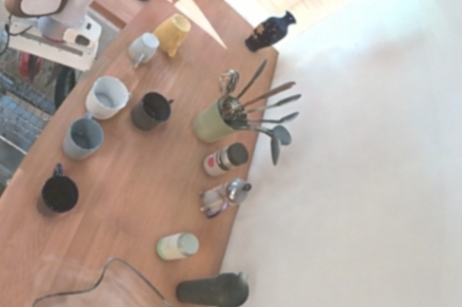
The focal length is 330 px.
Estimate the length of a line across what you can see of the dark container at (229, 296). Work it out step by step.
True span ~ 7.5 cm
Edges: (211, 276), (211, 306)
Apparent span = 306 - 276 = 30 px
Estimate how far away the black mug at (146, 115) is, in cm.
95.1
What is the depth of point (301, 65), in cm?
131.9
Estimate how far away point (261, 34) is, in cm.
130.6
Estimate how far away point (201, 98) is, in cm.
113.8
